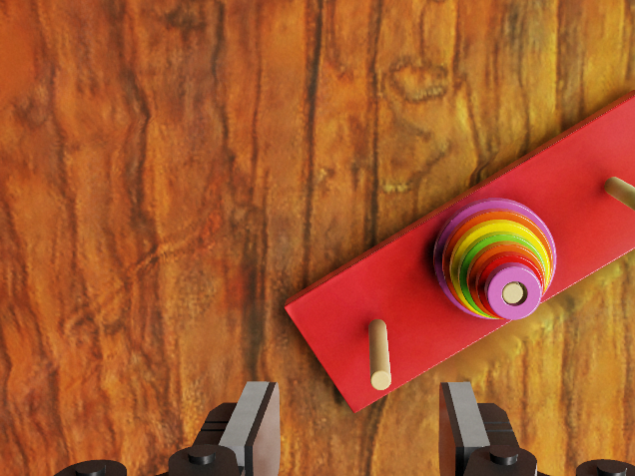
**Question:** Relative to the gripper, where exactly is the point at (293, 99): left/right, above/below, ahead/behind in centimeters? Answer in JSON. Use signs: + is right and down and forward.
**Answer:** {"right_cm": -3.4, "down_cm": -6.4, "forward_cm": 20.1}

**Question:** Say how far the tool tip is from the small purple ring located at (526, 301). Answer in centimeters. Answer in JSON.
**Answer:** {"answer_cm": 14.3}

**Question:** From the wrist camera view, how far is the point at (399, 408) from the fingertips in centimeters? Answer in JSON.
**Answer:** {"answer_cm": 21.8}

